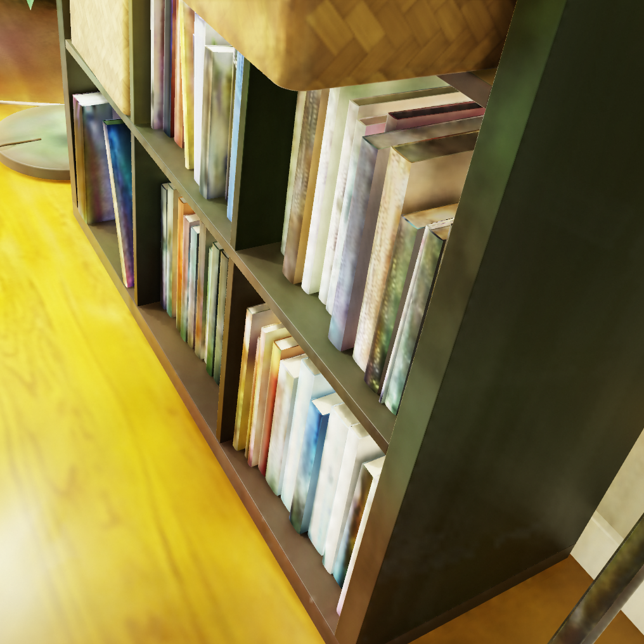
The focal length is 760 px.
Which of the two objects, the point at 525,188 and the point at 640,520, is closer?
the point at 525,188

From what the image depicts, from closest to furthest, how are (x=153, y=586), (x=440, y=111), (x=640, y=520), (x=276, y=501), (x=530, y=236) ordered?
(x=530, y=236) < (x=640, y=520) < (x=440, y=111) < (x=153, y=586) < (x=276, y=501)

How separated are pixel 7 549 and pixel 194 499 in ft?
0.842

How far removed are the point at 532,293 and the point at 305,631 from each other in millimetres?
590

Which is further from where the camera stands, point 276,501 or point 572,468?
point 276,501

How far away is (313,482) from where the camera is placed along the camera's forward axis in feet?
3.209

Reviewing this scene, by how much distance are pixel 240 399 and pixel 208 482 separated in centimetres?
15.5

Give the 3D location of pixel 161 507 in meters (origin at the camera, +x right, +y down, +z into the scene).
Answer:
(-0.230, 0.266, 1.091)

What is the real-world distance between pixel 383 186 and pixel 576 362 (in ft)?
0.823

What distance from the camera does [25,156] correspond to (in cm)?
173.3

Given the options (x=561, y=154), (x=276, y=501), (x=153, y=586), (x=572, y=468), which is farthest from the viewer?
(x=276, y=501)

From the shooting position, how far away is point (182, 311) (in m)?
1.281

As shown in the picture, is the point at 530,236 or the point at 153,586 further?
the point at 153,586

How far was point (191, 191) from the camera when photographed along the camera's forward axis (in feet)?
3.349

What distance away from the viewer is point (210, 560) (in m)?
1.037

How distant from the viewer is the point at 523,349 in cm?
65.7

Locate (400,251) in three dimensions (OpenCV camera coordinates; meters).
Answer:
(0.069, -0.062, 0.666)

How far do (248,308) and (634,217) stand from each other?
50.7cm

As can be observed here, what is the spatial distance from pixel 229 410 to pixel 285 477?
13.4cm

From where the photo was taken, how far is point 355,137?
28.91 inches

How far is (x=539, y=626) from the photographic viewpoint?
102.6cm

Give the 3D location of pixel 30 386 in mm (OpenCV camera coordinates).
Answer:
(-474, 105, 1235)

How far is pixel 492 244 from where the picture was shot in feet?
1.767
